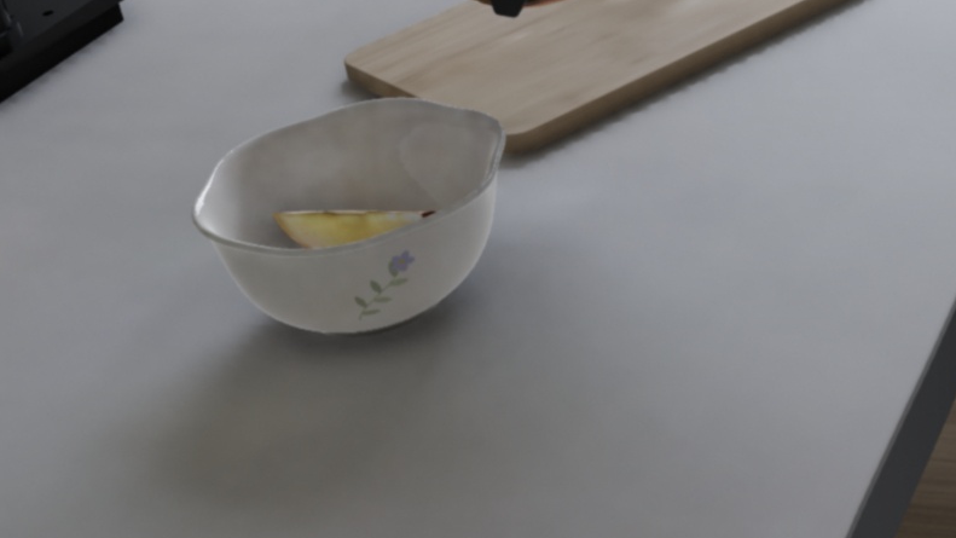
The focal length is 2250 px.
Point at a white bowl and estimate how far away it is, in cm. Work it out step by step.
Pixel: (419, 267)
Opposite edges: (202, 189), (488, 235)
Size in pixels = sqrt((488 - 202)^2 + (235 - 189)^2) = 290 px
Physical size: about 11.5 cm
Distance from the camera = focal length * physical size / size in pixels = 2250 * 11.5 / 290 = 89.2 cm
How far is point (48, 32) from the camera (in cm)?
115.4
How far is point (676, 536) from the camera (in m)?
0.715
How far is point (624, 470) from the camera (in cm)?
75.2
